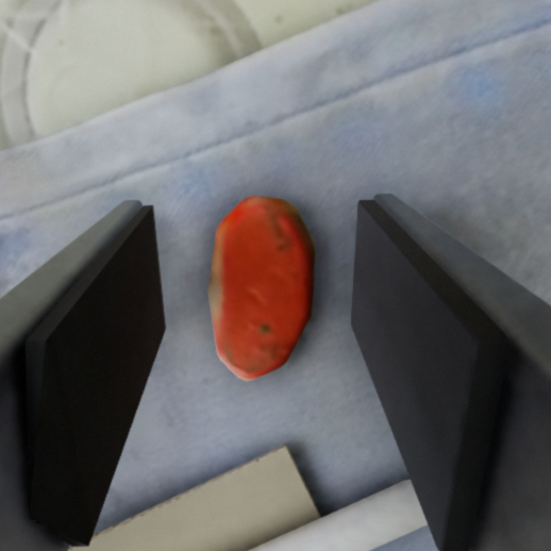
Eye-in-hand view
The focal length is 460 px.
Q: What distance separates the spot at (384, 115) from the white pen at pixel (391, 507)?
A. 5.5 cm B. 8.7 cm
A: B.
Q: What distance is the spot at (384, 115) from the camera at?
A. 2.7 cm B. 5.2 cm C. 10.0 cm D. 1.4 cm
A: C.
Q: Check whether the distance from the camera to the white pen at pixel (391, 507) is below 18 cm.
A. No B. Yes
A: B.
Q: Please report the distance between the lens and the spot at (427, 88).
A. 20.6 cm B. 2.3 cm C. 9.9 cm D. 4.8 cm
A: C.
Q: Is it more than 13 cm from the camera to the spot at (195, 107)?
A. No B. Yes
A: A.
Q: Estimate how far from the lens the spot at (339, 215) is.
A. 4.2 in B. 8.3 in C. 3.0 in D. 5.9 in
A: A.
